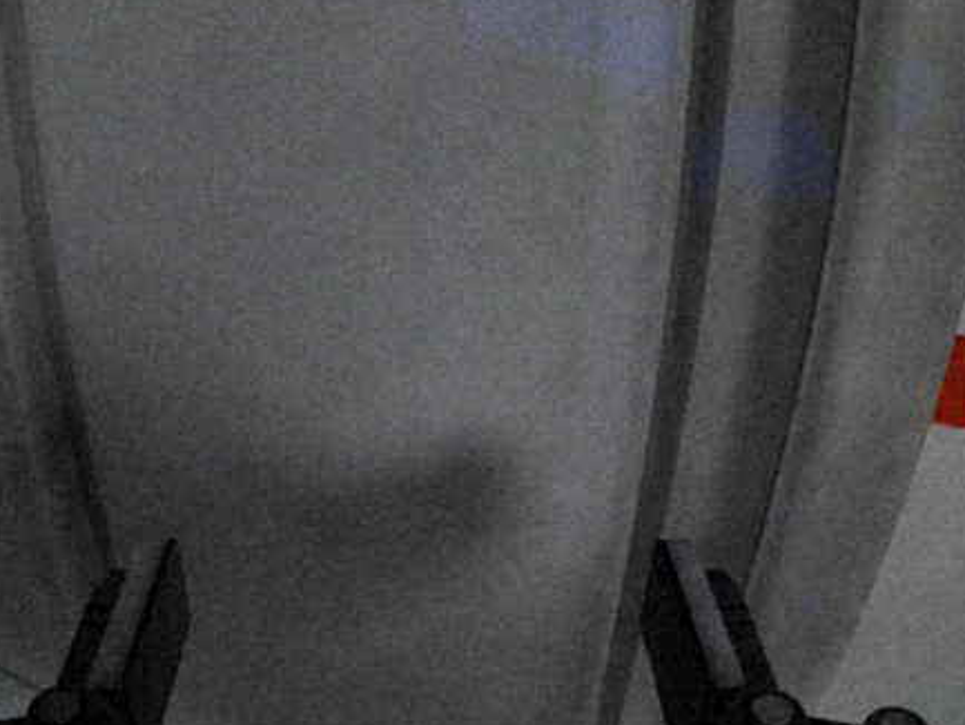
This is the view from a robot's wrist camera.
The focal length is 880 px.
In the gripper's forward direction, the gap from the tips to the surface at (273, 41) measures 0.07 meters.
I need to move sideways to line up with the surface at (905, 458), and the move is 0.10 meters to the right.
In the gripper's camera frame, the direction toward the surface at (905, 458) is up.
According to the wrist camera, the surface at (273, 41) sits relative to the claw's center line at 0.08 meters up.
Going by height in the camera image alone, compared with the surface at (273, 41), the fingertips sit lower.
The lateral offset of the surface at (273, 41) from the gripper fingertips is 0.03 meters to the left.
